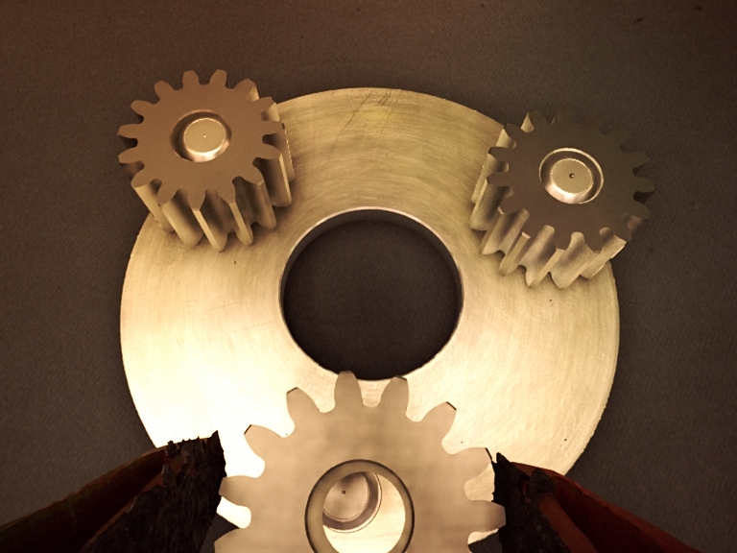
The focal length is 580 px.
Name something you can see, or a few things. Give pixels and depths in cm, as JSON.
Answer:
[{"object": "steel planetary gear", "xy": [434, 528], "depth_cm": 8.3}]

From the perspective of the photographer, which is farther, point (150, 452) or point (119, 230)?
point (119, 230)

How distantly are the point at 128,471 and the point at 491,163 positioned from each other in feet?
0.36

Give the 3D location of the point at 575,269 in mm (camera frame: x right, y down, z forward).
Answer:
(53, -2, 149)

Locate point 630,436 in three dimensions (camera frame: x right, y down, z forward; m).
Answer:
(0.070, 0.043, 0.157)

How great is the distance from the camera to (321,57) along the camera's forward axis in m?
0.20

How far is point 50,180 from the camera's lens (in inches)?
7.16

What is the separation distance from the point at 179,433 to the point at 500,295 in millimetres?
92

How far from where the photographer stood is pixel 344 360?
16.3 cm

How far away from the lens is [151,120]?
149mm

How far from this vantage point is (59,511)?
63mm

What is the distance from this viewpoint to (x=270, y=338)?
15.7 centimetres

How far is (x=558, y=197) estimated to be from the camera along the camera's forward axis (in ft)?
0.48

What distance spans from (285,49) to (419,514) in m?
0.17

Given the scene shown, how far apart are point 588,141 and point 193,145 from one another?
10.1cm

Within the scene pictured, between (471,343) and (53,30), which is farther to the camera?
(53,30)

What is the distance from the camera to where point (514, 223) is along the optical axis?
5.88 inches

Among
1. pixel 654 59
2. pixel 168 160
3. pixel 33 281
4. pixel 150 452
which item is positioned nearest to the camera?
pixel 150 452
